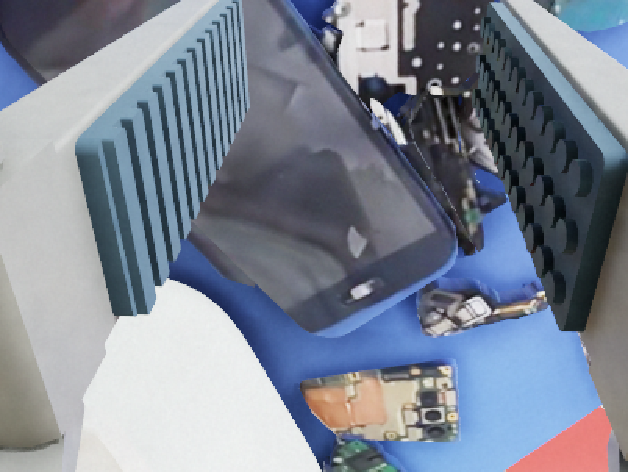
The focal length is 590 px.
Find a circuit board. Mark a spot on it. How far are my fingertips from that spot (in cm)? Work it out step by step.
Where the fingertips would meet: at (360, 55), depth ~ 9.9 cm
Circuit board: at (361, 411), depth ~ 23.0 cm
Ahead = object depth - fingertip depth = 23.0 - 9.9 = 13.1 cm
Right of the fingertips ~ 0.3 cm
Down from the fingertips ~ 11.4 cm
Distance = sqrt(ahead**2 + right**2 + down**2) = sqrt(13.1**2 + 0.3**2 + 11.4**2) = 17.4 cm
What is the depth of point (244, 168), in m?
0.176
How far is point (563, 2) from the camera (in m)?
0.157
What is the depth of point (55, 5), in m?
0.155
